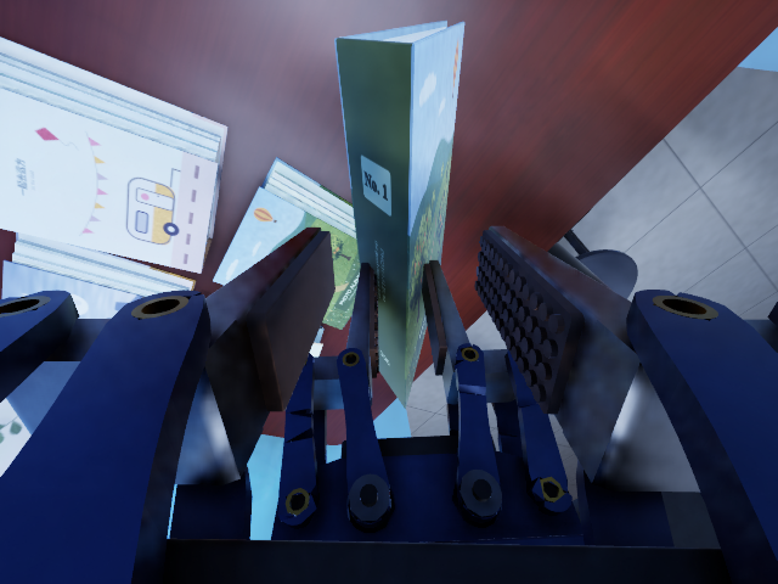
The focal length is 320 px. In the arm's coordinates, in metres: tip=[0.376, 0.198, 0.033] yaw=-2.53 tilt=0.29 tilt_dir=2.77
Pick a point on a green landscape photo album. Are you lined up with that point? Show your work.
Green landscape photo album: pixel (411, 147)
Spot straight below the gripper: (391, 222)
Error right in the picture ≈ 0.005 m
Error up in the picture ≈ 0.031 m
Picture right, in the arm's axes = (cos(yaw), sin(yaw)) = (cos(-2.53), sin(-2.53)) = (-0.819, -0.574)
Picture up, in the arm's axes = (-sin(yaw), cos(yaw)) = (0.574, -0.819)
Move = error right × picture right + error up × picture up = 0.005 × (-0.819, -0.574) + 0.031 × (0.574, -0.819) = (0.014, -0.028) m
New position = tip + move = (0.376, 0.198) + (0.014, -0.028) = (0.390, 0.170) m
Length of the move = √(0.014² + (-0.028)²) = 0.031 m
Lined up (within 0.02 m)? 0.031 ≥ 0.02, so no
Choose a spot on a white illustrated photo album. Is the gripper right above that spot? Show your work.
White illustrated photo album: pixel (75, 119)
Spot straight below the gripper: (391, 222)
Error right in the picture ≈ -0.242 m
Error up in the picture ≈ 0.006 m
Picture right, in the arm's axes = (cos(yaw), sin(yaw)) = (cos(-2.53), sin(-2.53)) = (-0.819, -0.574)
Picture up, in the arm's axes = (-sin(yaw), cos(yaw)) = (0.574, -0.819)
Move = error right × picture right + error up × picture up = -0.242 × (-0.819, -0.574) + 0.006 × (0.574, -0.819) = (0.202, 0.134) m
New position = tip + move = (0.376, 0.198) + (0.202, 0.134) = (0.578, 0.332) m
Length of the move = √(0.202² + 0.134²) = 0.242 m
Lined up (within 0.02 m)? 0.242 ≥ 0.02, so no
